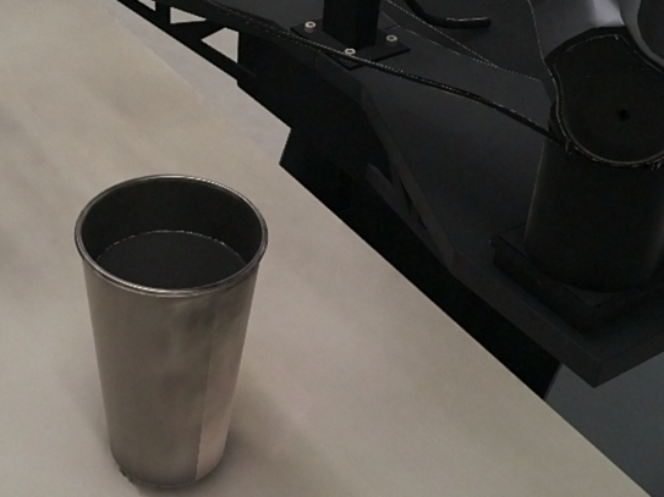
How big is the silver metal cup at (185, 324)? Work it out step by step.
True size ≈ 15.7 cm
Edges: (160, 174), (210, 471)
Size in pixels = √((210 - 160)² + (471 - 174)²) = 301 px
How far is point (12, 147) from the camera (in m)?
0.868
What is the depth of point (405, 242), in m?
1.103
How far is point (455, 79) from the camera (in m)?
0.882
